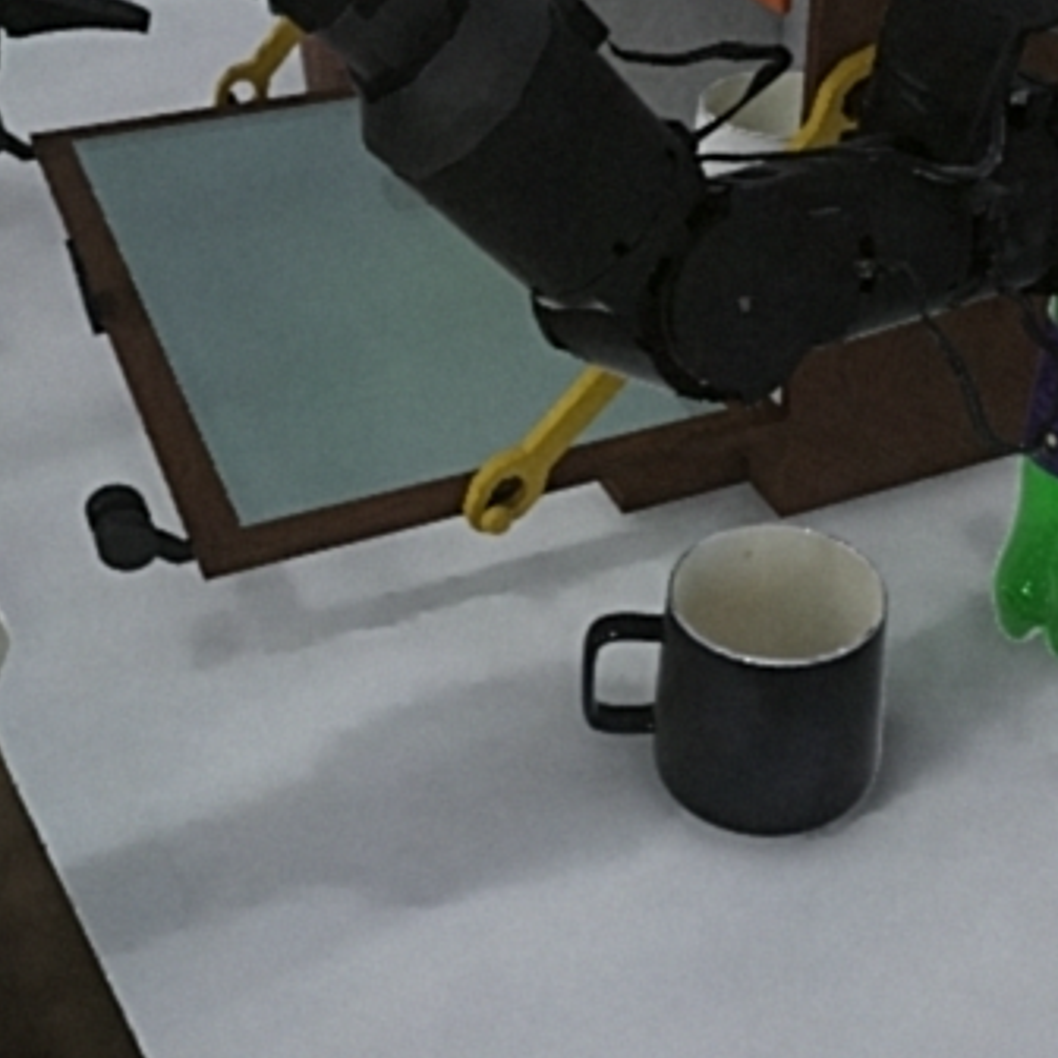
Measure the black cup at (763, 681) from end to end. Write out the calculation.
Real size ~ 11.6 cm
Edge pixels: (579, 681), (884, 681)
Size in pixels = 884 - 579 = 305 px
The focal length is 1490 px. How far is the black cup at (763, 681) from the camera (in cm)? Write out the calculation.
Distance = focal length * real size / size in pixels = 1490 * 11.6 / 305 = 56.7 cm
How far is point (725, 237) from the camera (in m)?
0.39
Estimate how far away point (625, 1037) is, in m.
0.52
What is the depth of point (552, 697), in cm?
64.1
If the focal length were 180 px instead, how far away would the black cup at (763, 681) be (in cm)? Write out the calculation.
Distance = focal length * real size / size in pixels = 180 * 11.6 / 305 = 6.8 cm
